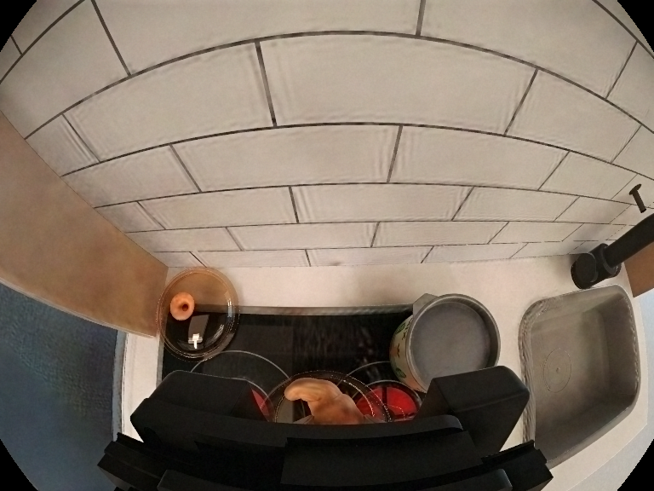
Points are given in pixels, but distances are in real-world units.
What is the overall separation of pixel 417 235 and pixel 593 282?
22.9 centimetres

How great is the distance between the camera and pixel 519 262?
21.8 cm

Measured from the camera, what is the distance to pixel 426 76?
0.072 meters

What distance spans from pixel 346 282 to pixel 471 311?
0.344ft

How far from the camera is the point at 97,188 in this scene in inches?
4.52

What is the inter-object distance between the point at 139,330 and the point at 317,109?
22.1 centimetres

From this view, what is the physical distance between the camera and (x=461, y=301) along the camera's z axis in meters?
0.153

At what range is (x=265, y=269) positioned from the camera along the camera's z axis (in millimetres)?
227

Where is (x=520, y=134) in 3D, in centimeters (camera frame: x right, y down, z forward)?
(8.7, -5.0, 8.8)

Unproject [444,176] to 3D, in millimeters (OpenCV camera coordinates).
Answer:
(59, -34, 119)

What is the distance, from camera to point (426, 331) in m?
0.149

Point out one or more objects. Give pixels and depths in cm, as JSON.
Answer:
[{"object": "croissant", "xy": [328, 401], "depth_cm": 13.2}, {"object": "clear pot lid", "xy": [194, 298], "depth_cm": 19.4}]

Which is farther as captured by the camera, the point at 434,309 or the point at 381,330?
the point at 381,330

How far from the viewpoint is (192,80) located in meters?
0.070

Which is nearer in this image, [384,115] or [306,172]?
[384,115]

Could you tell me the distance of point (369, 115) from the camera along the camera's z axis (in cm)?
8.9

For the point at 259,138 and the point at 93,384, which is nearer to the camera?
the point at 259,138

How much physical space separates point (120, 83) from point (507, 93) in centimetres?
14.7
